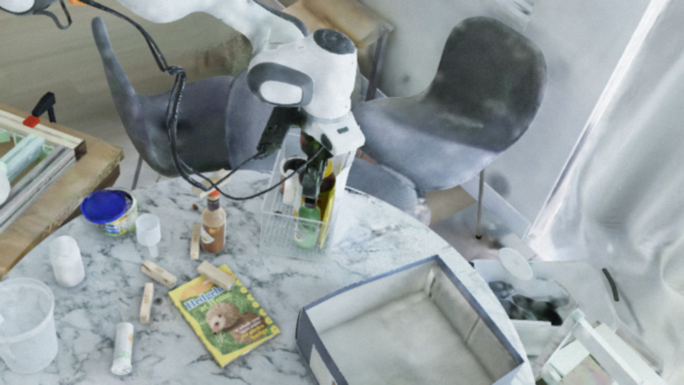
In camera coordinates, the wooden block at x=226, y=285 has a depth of 4 ft.
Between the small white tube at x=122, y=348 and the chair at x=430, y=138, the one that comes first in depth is the small white tube.
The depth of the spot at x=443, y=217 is 8 ft.
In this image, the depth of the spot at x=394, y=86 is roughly 9 ft.
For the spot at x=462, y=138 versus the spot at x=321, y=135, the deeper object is the spot at x=462, y=138.
